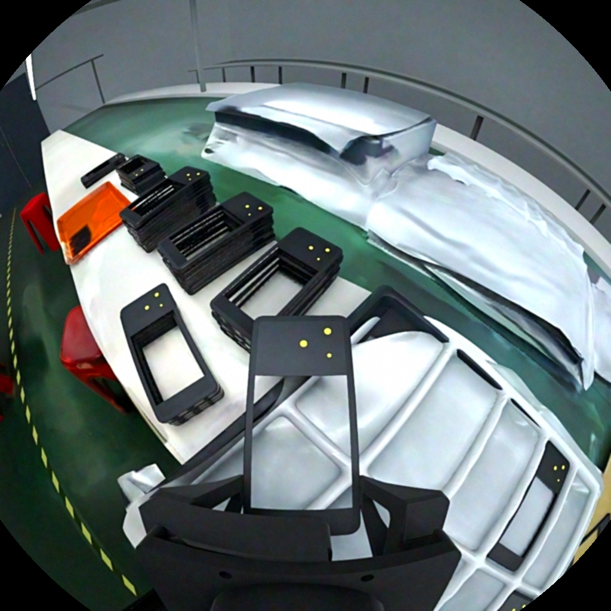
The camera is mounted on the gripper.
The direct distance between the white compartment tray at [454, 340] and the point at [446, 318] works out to 11 cm.
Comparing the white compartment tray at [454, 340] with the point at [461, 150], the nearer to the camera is the white compartment tray at [454, 340].
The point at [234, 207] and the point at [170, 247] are 11 cm apart.
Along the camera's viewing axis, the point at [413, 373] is 25 cm out.
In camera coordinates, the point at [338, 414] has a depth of 23 cm.
